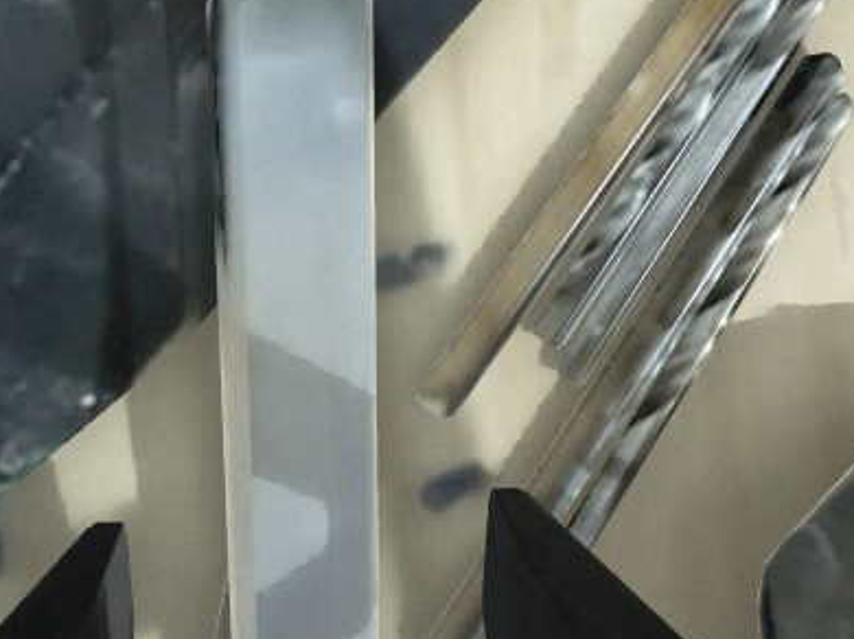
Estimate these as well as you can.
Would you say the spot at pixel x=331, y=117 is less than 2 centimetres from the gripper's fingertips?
no
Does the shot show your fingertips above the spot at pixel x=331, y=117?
no
